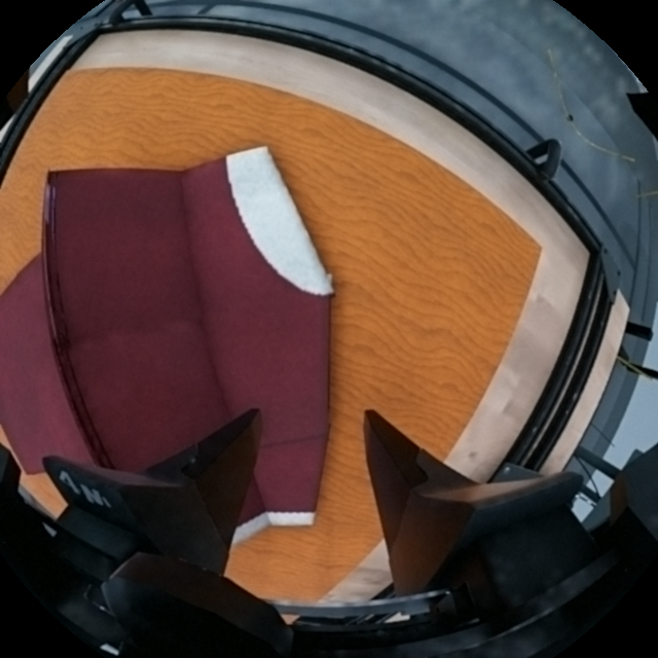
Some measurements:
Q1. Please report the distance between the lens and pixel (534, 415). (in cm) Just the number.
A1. 26.1

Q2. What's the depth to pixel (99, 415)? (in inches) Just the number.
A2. 3.3

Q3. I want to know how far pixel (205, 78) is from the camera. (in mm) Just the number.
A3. 121

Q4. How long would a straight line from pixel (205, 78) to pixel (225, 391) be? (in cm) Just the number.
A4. 21.2

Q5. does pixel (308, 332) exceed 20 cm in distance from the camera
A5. No.

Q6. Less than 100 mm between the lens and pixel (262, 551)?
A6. No.

